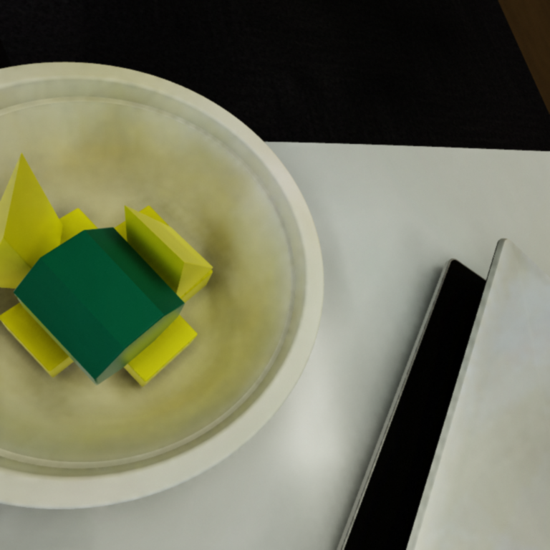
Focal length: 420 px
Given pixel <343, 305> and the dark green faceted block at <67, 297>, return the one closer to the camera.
dark green faceted block at <67, 297>
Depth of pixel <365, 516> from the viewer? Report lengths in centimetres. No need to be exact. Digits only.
19
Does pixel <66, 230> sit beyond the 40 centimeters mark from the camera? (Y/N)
N.
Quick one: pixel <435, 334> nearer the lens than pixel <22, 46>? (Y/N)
Y.
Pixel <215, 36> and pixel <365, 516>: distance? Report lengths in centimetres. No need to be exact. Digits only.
140
